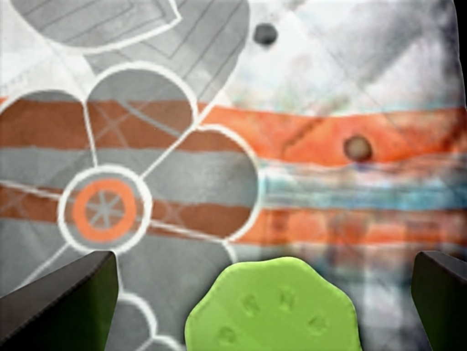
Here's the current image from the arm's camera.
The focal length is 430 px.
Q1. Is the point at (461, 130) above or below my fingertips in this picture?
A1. In the picture, the point at (461, 130) is above the fingertips.

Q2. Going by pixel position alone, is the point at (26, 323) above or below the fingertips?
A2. In the photo, the point at (26, 323) is below the fingertips.

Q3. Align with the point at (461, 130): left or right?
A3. I'm going with right.

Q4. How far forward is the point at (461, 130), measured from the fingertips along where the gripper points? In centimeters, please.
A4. 5.0 centimeters or so.

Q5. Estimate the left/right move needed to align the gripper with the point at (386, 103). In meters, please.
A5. From here, 0.041 meters to the right.

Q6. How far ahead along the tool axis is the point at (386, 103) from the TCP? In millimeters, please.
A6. Approx. 55 millimeters.

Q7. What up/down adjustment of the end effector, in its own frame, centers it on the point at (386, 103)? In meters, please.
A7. Shift 0.028 meters up.

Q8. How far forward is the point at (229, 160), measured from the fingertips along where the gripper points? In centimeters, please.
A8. 4.5 centimeters or so.

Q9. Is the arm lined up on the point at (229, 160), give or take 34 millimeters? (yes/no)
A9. Yes

